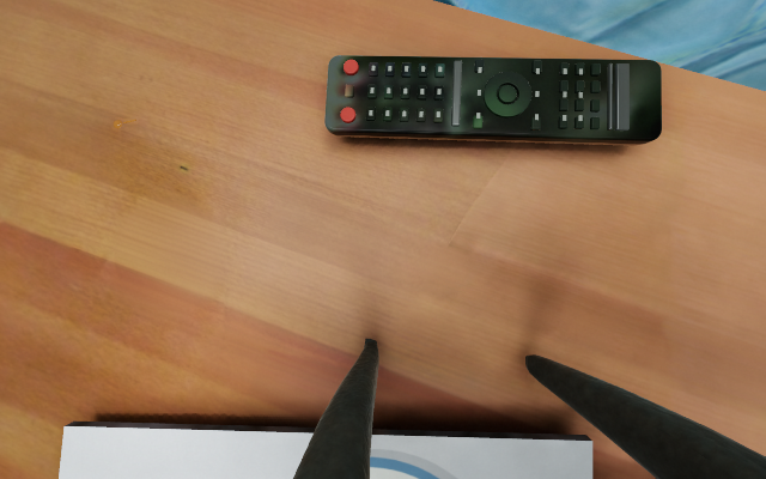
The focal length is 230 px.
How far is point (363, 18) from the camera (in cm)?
14.5
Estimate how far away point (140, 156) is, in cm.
14.7
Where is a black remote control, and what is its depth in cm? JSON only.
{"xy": [558, 116], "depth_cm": 11.9}
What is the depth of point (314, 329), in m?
0.137
